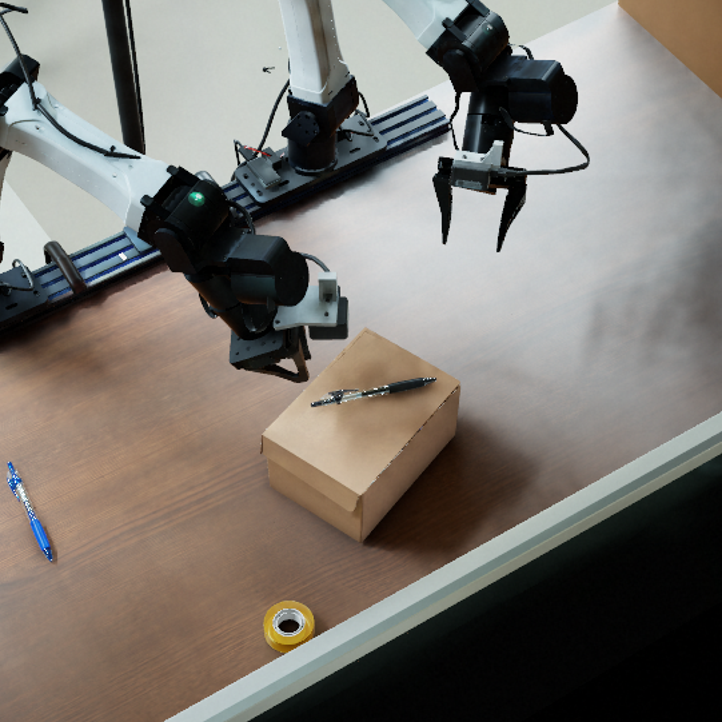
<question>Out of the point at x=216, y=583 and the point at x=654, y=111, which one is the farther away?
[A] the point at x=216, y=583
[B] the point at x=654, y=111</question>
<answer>[B] the point at x=654, y=111</answer>
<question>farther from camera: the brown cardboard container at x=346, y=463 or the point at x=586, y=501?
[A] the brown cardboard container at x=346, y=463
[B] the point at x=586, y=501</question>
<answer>[A] the brown cardboard container at x=346, y=463</answer>
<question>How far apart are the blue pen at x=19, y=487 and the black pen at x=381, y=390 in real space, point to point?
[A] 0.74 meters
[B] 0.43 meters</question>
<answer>[B] 0.43 meters</answer>
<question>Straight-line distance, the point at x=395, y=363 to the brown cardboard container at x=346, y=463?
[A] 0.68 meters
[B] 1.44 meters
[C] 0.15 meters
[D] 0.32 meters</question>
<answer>[C] 0.15 meters</answer>
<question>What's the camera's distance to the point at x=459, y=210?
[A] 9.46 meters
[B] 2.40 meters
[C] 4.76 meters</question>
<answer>[B] 2.40 meters</answer>
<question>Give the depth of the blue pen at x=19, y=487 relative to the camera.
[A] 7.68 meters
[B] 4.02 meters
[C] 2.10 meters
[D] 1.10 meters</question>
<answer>[C] 2.10 meters</answer>
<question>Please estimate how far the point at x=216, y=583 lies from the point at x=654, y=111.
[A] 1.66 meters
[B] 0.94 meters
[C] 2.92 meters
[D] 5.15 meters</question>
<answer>[B] 0.94 meters</answer>
